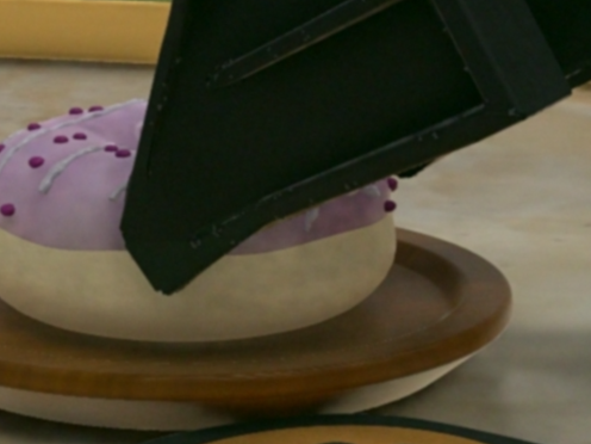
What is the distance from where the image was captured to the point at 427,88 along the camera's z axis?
501mm

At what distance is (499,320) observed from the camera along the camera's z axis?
56.9 cm

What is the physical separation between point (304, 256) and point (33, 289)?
44mm

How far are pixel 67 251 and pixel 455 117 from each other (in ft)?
0.296

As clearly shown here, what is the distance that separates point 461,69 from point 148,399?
0.251 feet

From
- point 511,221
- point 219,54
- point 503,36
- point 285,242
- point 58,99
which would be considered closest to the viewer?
point 503,36

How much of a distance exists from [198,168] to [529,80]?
61mm

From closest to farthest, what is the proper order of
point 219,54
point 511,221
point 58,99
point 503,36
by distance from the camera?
point 503,36
point 219,54
point 511,221
point 58,99

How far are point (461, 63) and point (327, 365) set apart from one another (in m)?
0.064

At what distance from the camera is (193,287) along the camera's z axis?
0.553m

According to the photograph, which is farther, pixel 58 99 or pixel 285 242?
pixel 58 99

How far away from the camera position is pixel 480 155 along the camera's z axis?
729 millimetres

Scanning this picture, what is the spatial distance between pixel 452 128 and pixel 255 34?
43 millimetres

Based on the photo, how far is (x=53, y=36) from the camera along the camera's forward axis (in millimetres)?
810

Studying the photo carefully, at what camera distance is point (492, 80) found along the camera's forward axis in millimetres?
477

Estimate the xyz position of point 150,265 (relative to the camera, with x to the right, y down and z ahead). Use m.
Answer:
(-0.022, 0.007, 0.529)

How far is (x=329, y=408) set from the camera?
0.549 metres

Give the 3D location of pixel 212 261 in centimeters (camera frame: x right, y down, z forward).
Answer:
(-1.2, 0.6, 52.3)

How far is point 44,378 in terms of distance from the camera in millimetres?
539

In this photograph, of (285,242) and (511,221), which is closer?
(285,242)

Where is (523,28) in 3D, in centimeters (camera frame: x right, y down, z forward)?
(3.2, -2.7, 49.0)

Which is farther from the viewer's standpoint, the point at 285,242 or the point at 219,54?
the point at 285,242

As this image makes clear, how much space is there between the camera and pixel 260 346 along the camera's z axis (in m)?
0.563
